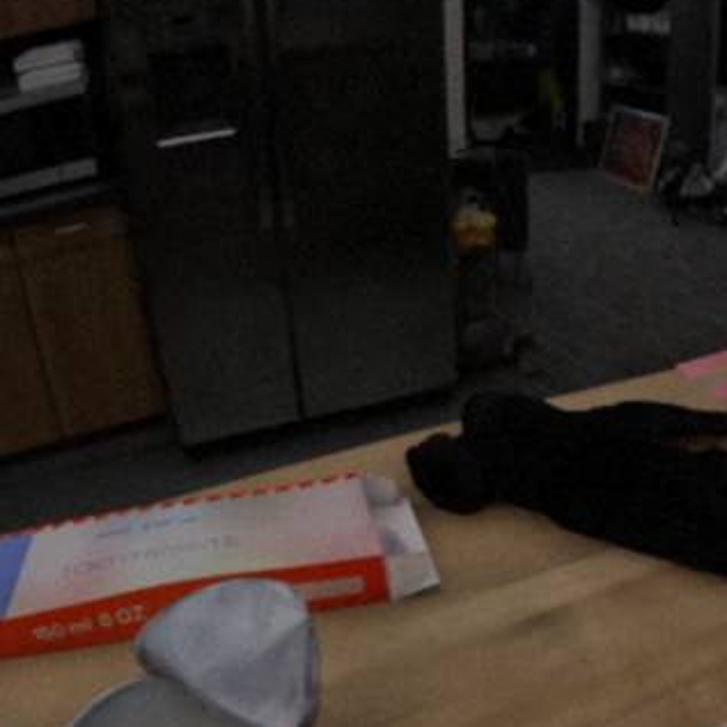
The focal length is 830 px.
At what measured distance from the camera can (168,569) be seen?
1.318 ft

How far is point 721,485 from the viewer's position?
0.437 meters

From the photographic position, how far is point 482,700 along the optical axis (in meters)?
0.342

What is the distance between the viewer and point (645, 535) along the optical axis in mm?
420

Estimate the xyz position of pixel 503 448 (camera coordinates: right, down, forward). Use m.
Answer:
(0.085, 0.051, 0.495)

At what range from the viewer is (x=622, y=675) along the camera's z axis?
0.345 metres

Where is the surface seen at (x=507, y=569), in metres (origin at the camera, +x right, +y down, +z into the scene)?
(0.076, 0.109, 0.424)

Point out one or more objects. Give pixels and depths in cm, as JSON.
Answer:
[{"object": "black glove", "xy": [602, 491], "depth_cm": 45.3}]

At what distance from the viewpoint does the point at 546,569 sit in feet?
1.378

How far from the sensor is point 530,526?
0.456m

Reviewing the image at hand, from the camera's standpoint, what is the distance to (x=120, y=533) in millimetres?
444
